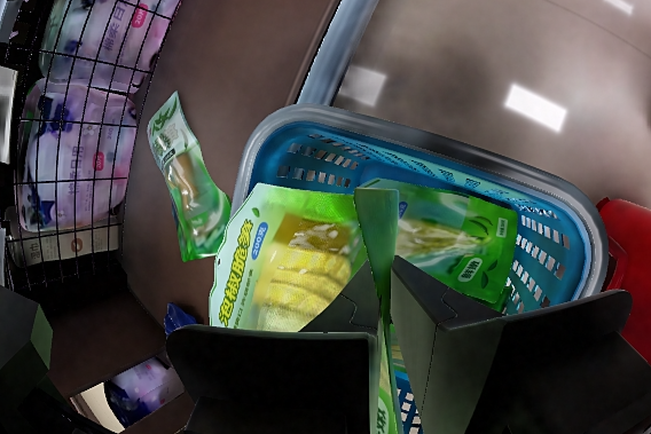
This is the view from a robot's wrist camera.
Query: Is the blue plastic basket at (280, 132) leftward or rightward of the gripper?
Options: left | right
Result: left
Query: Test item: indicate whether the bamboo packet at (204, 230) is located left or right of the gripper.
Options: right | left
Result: left
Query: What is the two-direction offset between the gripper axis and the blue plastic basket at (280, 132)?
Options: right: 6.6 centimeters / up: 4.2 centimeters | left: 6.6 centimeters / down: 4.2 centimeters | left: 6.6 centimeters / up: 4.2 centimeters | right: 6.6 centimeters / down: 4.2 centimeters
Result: left: 6.6 centimeters / up: 4.2 centimeters
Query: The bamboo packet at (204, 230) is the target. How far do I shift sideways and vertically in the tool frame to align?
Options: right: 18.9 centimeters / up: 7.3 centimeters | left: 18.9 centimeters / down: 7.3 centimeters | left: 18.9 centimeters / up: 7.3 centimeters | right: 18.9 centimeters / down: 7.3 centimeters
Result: left: 18.9 centimeters / down: 7.3 centimeters
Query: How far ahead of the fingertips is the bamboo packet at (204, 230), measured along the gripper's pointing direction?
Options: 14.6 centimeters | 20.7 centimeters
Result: 20.7 centimeters
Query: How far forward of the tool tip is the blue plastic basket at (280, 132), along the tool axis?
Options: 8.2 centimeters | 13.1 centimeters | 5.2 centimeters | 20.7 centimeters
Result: 13.1 centimeters
